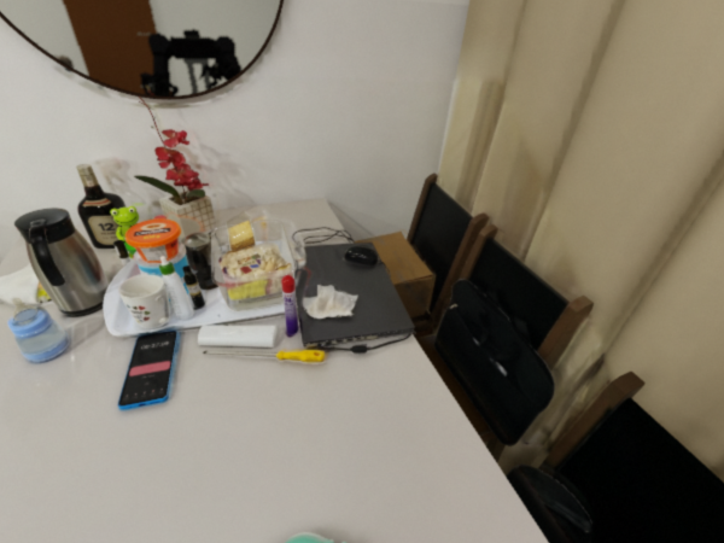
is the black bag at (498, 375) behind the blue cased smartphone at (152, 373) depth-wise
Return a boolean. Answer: true
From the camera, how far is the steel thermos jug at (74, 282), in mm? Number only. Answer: 753
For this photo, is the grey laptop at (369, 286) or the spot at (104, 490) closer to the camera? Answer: spot at (104, 490)
